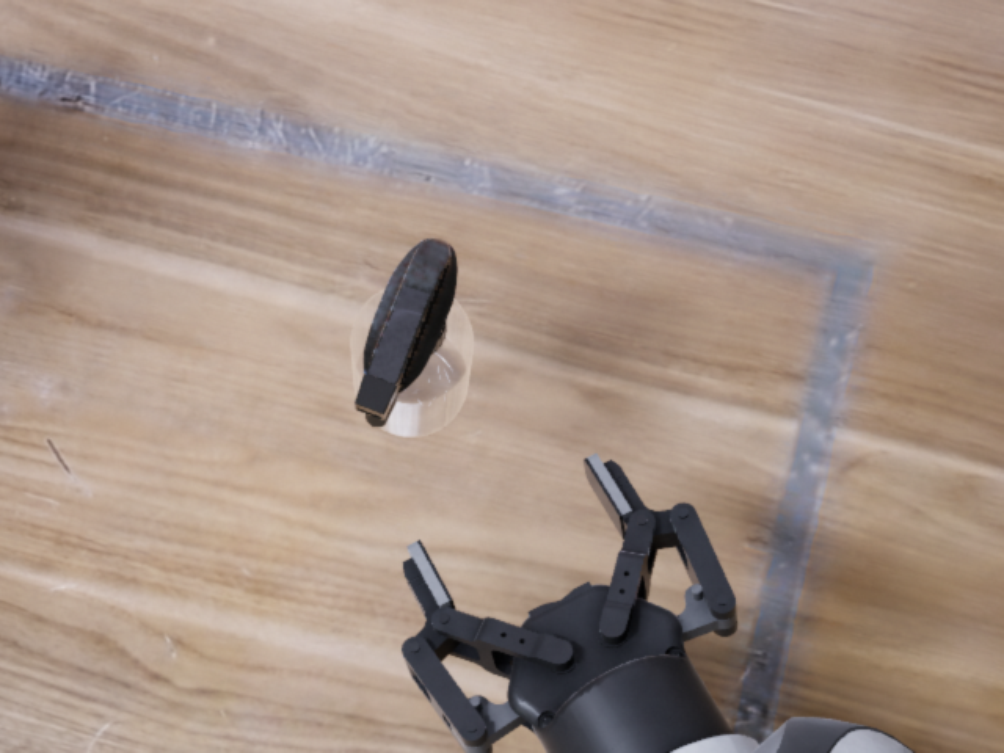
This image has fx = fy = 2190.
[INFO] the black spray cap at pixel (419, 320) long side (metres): 0.094
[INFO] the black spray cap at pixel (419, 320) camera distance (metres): 0.974
